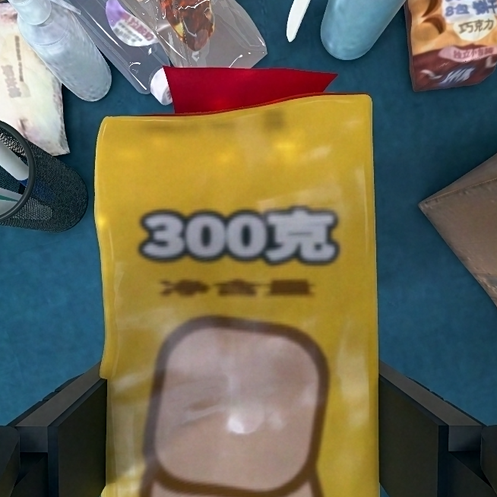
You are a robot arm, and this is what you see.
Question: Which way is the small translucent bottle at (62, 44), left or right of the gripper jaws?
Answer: left

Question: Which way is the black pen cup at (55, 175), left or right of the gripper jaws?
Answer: left

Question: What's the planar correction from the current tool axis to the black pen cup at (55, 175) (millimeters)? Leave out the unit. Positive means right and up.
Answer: (-168, 119)

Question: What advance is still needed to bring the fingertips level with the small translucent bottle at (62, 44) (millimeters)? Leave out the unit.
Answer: 176

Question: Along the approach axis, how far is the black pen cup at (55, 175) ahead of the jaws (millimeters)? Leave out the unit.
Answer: 193

